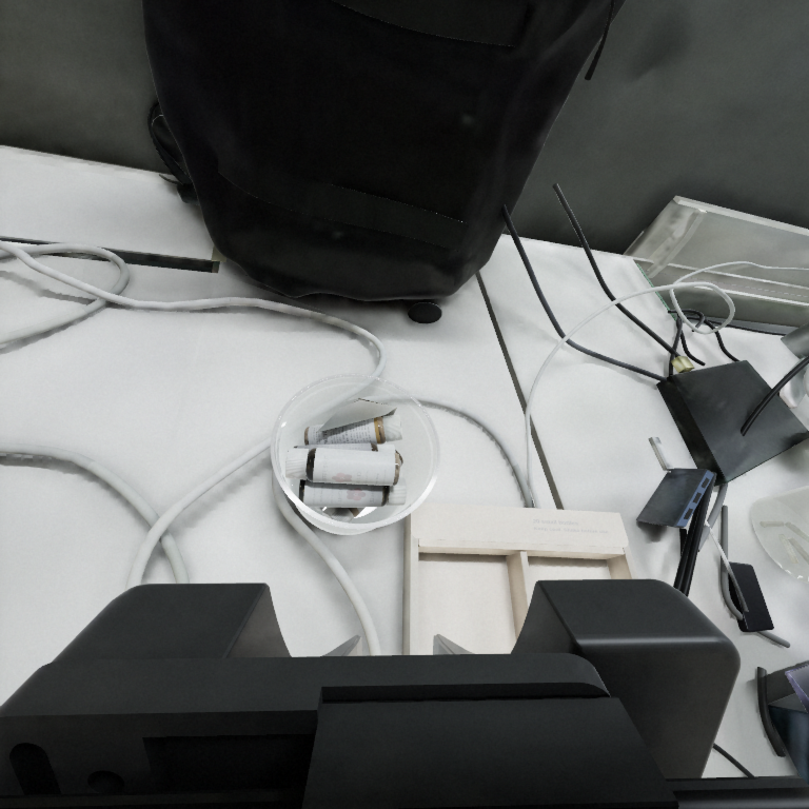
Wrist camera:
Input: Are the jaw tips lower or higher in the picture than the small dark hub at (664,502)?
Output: lower
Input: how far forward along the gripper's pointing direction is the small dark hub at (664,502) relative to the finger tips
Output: 0.203 metres
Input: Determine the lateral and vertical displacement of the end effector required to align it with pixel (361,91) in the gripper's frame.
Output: 0.026 metres to the left, 0.296 metres up
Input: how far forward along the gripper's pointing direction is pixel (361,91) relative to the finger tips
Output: 0.223 metres
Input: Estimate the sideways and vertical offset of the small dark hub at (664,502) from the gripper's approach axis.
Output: 0.277 metres to the right, 0.064 metres down
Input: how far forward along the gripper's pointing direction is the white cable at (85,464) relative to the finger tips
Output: 0.116 metres
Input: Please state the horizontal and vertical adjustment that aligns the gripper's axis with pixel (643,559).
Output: 0.239 metres to the right, 0.106 metres down
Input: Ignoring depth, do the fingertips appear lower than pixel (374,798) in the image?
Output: no
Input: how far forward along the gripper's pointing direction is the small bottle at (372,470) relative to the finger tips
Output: 0.111 metres
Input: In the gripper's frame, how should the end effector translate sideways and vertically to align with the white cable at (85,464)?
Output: 0.214 metres to the left, 0.027 metres up
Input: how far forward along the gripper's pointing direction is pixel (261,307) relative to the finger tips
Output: 0.270 metres
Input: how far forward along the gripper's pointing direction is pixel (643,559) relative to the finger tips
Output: 0.170 metres
